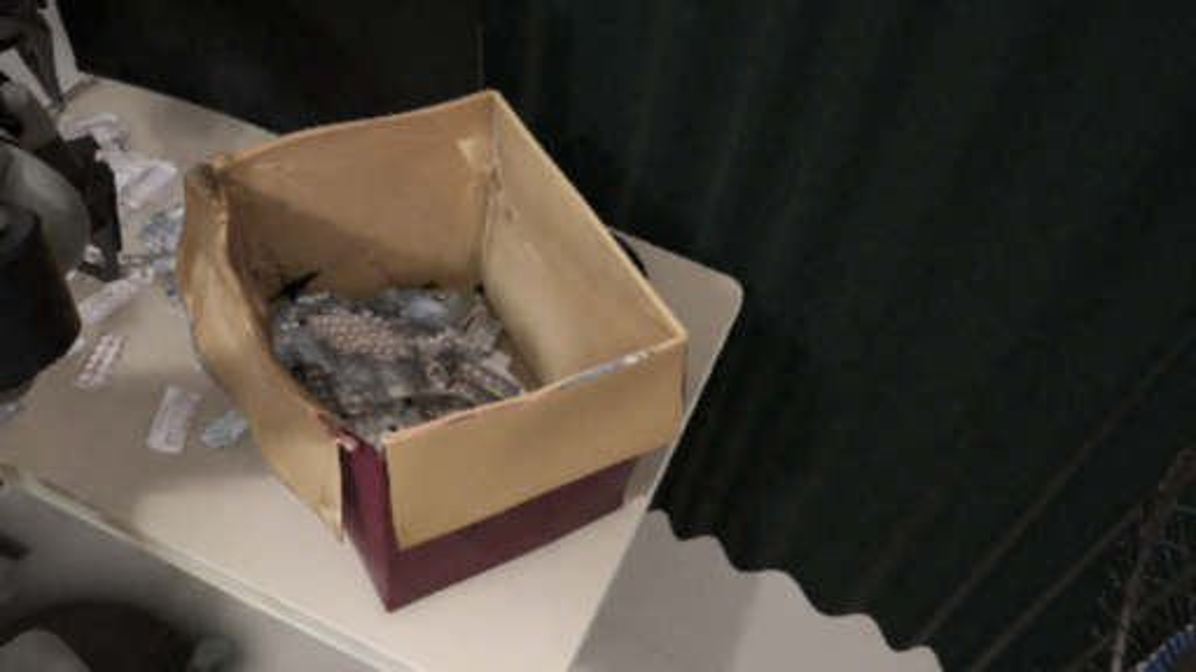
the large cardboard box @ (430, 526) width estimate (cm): 38.3
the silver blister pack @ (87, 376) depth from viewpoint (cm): 117.1
